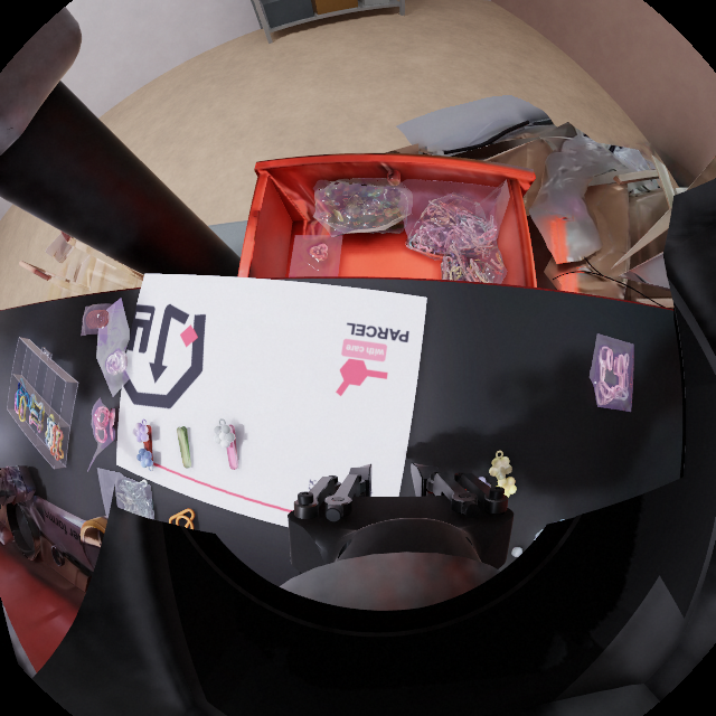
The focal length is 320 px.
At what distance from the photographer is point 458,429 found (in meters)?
0.273

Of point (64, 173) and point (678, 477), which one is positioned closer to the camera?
point (64, 173)

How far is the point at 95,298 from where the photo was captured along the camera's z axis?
325mm

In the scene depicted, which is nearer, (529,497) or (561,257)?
(529,497)

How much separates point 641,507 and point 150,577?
2.8 cm

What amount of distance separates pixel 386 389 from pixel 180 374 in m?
0.214

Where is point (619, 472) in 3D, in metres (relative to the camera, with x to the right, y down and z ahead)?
(0.291, 0.128, 0.250)

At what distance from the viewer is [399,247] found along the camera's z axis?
0.489 meters

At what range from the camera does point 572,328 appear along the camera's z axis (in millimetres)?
274

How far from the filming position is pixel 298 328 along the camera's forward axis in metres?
0.292

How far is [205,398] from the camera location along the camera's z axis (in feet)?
0.958

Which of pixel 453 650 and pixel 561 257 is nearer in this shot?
pixel 453 650

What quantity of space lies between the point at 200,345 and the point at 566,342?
37.6 centimetres

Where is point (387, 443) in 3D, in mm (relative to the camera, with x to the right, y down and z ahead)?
(26, 76, 274)

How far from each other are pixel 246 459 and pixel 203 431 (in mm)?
55

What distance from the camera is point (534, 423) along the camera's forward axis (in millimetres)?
267

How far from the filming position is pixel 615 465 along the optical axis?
252 millimetres
